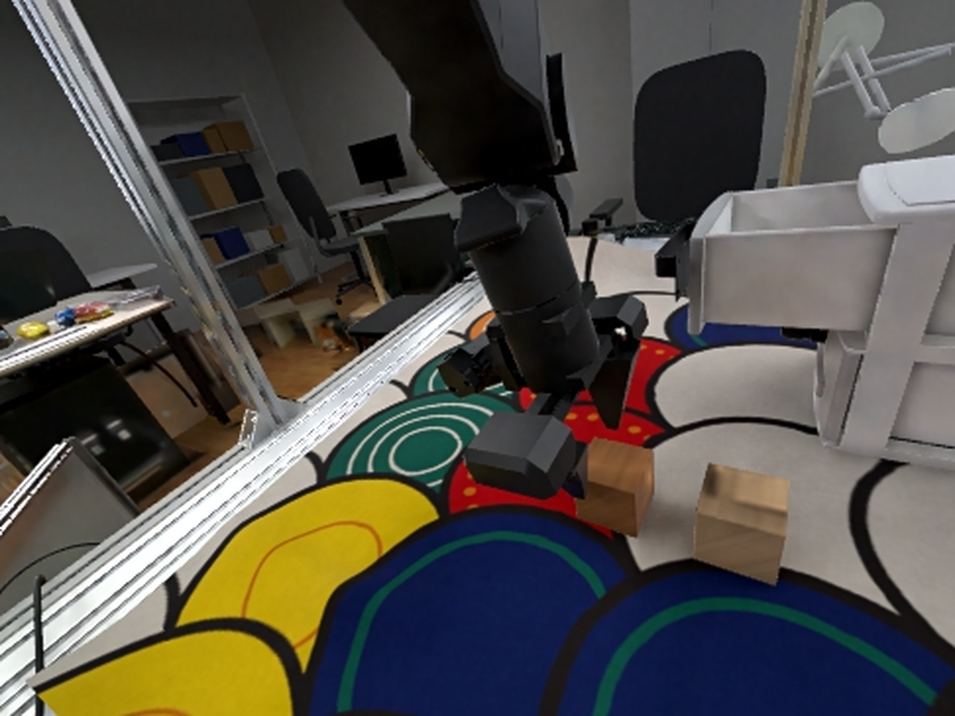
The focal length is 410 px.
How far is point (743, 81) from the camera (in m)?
1.49
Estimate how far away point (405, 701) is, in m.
0.26
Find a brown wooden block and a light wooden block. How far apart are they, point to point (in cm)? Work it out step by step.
Brown wooden block: pixel (616, 473), depth ≈ 31.8 cm
Light wooden block: pixel (735, 516), depth ≈ 26.7 cm
Offset in the image plane ≈ 6.4 cm
Depth offset = 31.8 − 26.7 = 5.1 cm
Total distance = √(offset in the image plane² + depth offset²) = √(6.4² + 5.1²) = 8.2 cm
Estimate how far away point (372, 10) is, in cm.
12.5
